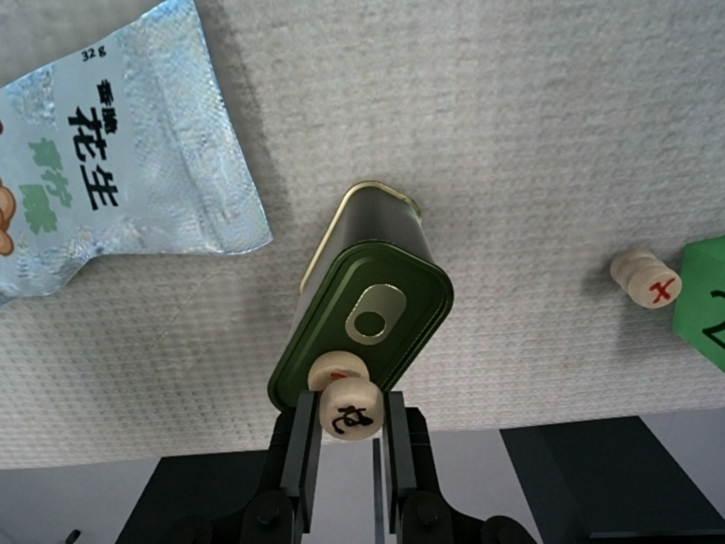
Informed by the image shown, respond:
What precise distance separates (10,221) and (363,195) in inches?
7.08

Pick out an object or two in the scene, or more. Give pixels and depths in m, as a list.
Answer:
- white snack bag [75, 191]: 0.167 m

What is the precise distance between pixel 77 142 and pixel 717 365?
36.4 centimetres

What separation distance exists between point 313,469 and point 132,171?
5.67 inches

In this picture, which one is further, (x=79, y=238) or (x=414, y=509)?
(x=79, y=238)

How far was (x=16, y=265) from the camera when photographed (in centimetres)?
18.7

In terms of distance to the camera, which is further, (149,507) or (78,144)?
(149,507)

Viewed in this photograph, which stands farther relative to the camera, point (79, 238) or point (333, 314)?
point (79, 238)

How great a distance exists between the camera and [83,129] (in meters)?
0.162

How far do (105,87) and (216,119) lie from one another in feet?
0.156

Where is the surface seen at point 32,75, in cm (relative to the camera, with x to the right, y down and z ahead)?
(-15.2, -9.1, 16.8)

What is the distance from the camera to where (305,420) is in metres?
0.117

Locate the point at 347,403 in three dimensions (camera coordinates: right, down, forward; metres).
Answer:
(-0.005, 0.045, 0.126)

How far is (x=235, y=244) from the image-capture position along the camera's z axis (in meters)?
0.187

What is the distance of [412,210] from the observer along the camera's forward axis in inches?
7.88

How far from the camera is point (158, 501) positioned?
16.80 inches

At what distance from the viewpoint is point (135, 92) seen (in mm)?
160

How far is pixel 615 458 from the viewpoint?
44.2cm
